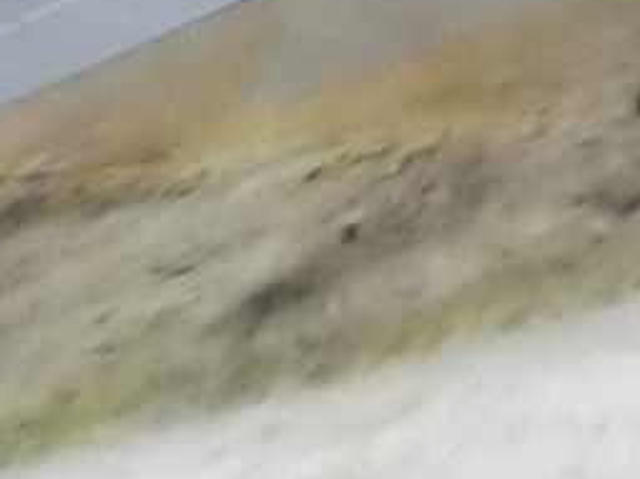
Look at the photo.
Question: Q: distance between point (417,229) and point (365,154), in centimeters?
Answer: I'd say 7.7cm.

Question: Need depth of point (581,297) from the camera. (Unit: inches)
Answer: Maybe 17.2in.

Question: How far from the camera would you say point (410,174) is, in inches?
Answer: It's roughly 21.8in from the lens.

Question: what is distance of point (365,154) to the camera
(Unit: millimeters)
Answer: Somewhere near 586mm.

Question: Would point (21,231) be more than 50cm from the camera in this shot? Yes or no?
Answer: Yes

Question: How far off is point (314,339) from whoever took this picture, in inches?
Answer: Maybe 19.4in.

